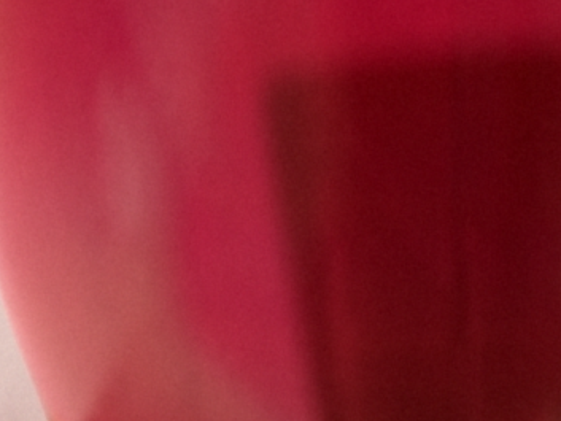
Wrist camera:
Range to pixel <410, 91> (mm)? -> 23 mm.
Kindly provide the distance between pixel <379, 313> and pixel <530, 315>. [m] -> 0.007 m.
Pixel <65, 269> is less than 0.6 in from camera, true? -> No.
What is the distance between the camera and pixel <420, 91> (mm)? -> 23 mm.
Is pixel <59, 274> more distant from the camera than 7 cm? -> No.
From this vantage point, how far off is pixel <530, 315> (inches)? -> 1.1 in.
